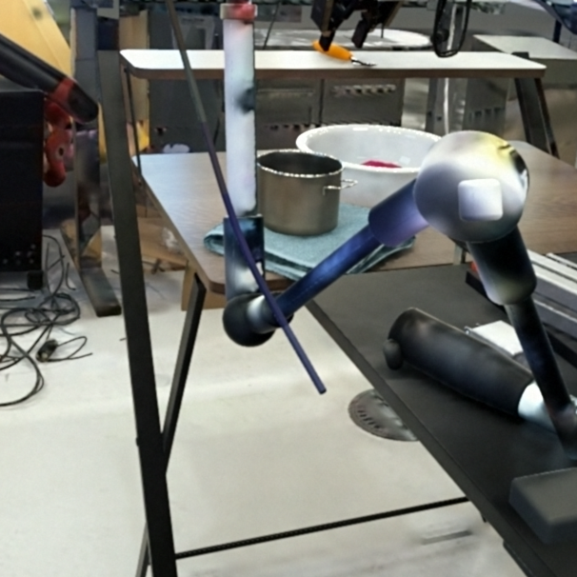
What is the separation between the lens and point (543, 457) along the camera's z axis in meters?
0.644

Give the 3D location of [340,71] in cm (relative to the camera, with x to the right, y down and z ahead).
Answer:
(7.2, -30.2, 133.5)

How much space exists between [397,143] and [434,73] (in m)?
0.170

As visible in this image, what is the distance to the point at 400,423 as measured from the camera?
207.1 centimetres

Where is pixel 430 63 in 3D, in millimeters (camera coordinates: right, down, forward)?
(212, -335, 1418)

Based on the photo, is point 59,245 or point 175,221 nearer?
point 175,221

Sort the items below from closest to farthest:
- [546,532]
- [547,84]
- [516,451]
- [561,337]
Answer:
1. [546,532]
2. [516,451]
3. [561,337]
4. [547,84]

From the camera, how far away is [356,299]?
862 mm

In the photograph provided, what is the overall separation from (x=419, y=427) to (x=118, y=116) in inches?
31.21

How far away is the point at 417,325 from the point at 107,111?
29.11 inches

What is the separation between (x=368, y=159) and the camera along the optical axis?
1288 mm

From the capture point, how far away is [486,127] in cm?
305.5

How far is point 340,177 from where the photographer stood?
1.020m

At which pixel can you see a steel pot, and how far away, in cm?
(312, 183), 99.1 cm

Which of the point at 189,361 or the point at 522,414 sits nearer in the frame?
the point at 522,414

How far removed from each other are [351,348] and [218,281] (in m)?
0.226

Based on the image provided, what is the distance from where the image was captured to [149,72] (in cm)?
125.3

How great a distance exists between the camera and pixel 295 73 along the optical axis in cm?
131.6
